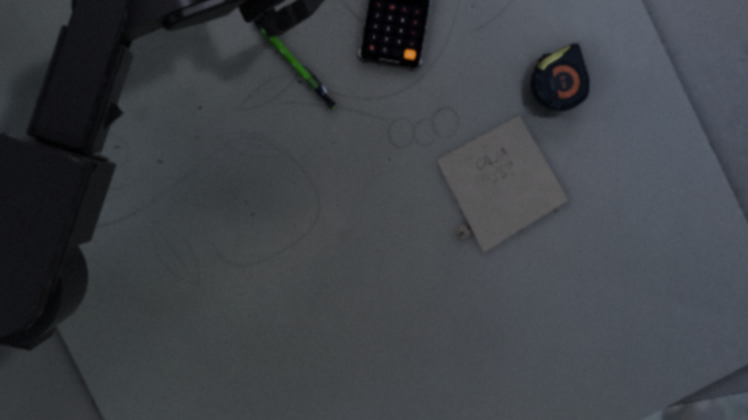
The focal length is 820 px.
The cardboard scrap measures 0.116 m across.
